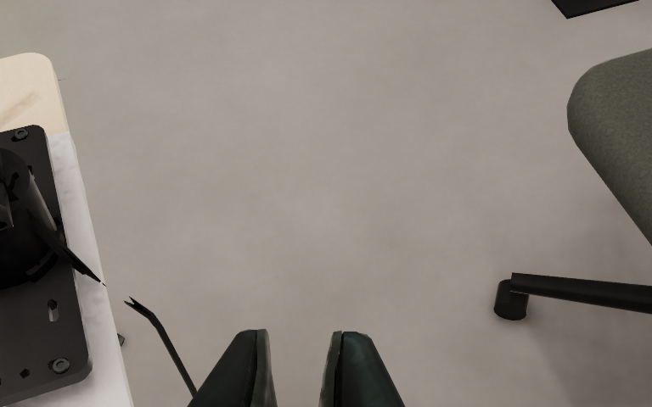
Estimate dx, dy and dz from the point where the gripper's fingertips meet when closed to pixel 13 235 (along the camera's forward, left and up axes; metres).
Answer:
(0.346, 0.171, 0.002)

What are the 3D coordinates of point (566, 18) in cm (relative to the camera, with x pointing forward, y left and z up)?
(167.6, -51.5, 39.7)

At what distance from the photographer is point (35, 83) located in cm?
63.4

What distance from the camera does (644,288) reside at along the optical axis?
112.4cm

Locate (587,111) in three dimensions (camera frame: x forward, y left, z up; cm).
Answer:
(88.3, -29.5, 10.4)

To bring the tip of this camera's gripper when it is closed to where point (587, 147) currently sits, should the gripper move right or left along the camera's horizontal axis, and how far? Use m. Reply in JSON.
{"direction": "right", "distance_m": 0.300}

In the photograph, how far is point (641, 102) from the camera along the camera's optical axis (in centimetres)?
87.8

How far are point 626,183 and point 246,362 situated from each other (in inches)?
32.49

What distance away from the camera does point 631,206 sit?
83.6cm

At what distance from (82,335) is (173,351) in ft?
0.479

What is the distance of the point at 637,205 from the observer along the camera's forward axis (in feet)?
2.708

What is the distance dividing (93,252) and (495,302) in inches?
32.75

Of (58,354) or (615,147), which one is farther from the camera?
(615,147)

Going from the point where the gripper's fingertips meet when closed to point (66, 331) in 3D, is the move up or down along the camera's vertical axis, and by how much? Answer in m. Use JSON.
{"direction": "down", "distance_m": 0.053}

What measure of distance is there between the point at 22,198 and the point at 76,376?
0.335 ft

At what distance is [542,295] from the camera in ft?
3.833

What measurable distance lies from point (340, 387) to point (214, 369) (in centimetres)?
1.3

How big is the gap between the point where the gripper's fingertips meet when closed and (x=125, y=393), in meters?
0.391

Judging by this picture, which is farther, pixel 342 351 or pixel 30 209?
pixel 30 209

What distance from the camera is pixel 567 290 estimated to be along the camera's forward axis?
3.773ft

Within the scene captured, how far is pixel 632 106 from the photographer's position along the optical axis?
874 millimetres

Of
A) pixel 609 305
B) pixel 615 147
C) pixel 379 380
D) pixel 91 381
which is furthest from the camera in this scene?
pixel 609 305

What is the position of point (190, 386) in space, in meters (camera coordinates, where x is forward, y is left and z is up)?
(0.633, 0.110, -0.148)

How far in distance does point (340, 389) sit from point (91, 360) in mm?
396

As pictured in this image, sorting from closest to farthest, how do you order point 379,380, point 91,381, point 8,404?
point 379,380, point 8,404, point 91,381

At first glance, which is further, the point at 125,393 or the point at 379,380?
the point at 125,393

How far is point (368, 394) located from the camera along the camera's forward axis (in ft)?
0.239
